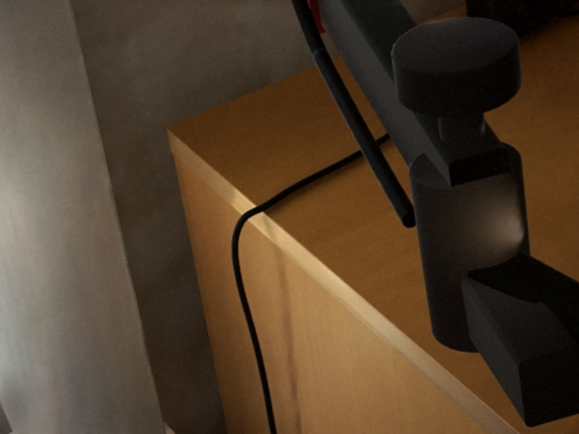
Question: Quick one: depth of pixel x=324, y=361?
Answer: Approximately 1178 millimeters.

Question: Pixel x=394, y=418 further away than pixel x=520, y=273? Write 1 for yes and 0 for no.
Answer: 1

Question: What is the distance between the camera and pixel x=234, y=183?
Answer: Approximately 1200 millimeters.

